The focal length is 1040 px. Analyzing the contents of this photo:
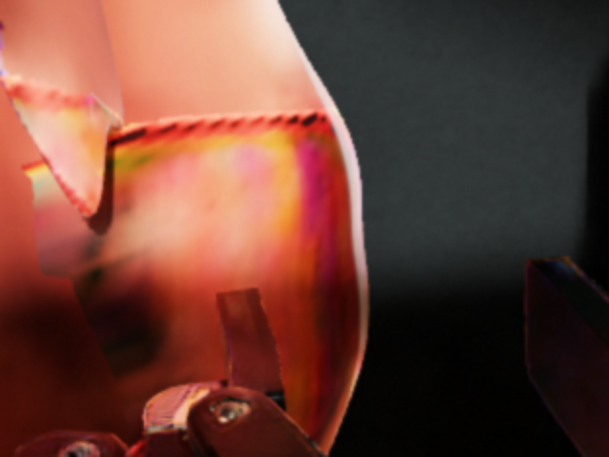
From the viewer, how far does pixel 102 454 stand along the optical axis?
0.117 meters

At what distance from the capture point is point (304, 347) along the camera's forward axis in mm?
200

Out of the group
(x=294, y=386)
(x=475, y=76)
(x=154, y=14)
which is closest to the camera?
(x=154, y=14)

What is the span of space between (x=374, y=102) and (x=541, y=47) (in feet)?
0.139

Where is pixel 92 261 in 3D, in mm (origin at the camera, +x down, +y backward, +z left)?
(6, -172, 35)

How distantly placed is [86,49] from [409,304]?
13.5 cm

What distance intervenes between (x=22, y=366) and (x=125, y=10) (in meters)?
0.068

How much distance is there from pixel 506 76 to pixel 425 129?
0.023m

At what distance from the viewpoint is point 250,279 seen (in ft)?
0.611

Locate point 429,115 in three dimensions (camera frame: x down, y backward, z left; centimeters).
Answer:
(-2.8, -25.8, -3.0)

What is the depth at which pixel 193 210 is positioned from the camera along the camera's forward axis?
0.175 m

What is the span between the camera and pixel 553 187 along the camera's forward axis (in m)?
0.266

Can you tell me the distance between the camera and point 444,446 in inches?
11.03

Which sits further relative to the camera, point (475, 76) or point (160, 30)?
point (475, 76)

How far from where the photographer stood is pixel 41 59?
14.0 cm

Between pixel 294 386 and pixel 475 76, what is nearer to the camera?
pixel 294 386

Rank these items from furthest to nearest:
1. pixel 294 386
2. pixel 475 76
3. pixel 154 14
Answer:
pixel 475 76
pixel 294 386
pixel 154 14

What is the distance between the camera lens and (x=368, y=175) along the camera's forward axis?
25.8 centimetres

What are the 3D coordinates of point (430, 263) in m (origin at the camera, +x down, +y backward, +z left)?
(0.009, -0.265, -0.031)

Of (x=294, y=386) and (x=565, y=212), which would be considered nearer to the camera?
(x=294, y=386)

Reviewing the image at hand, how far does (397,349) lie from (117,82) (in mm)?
129

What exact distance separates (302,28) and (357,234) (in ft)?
0.217

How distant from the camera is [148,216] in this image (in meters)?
0.172
